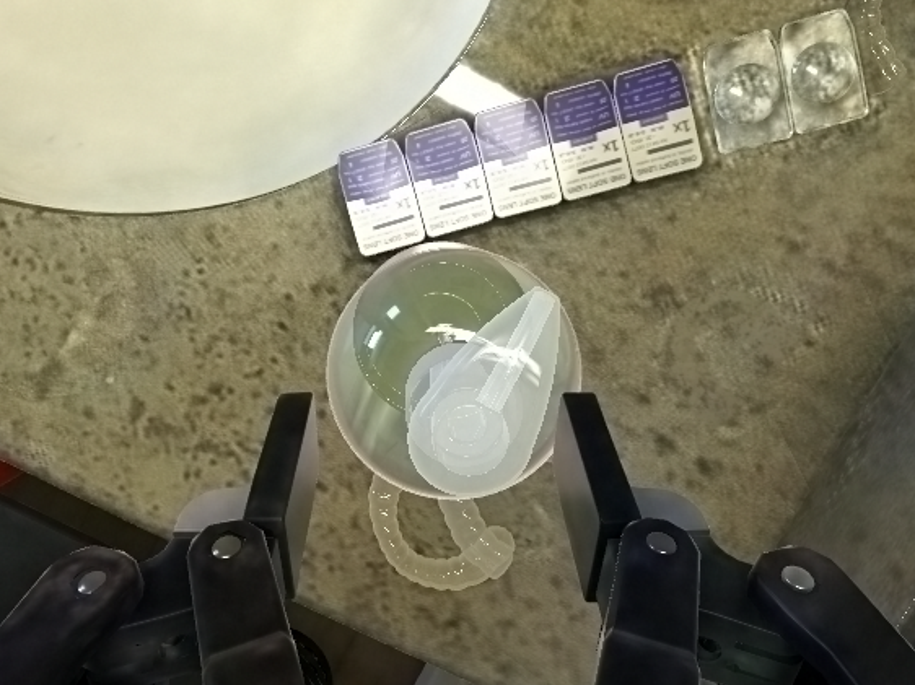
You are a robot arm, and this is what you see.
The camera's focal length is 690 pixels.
Q: Please, the length of the blister strip?
A: 14.7cm.
Q: Could you tell me whether the blister strip would fit into a gap 2.1cm wide?
A: No.
